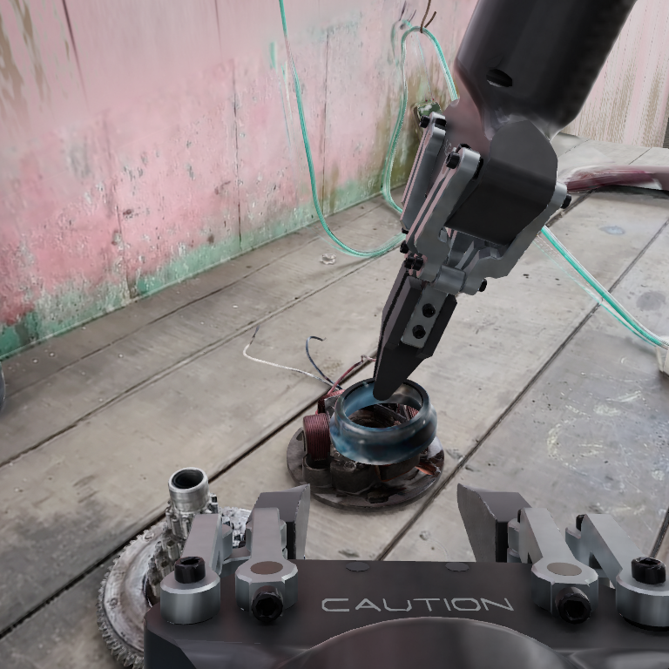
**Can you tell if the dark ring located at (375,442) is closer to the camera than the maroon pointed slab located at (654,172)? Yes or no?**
Yes.

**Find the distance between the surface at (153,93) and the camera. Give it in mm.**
Around 683 mm.

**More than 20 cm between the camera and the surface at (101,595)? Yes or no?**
Yes.

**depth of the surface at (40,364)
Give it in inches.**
24.7 in from the camera.

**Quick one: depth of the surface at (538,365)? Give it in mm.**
That's 621 mm.

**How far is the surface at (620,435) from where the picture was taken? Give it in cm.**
Its depth is about 52.2 cm.

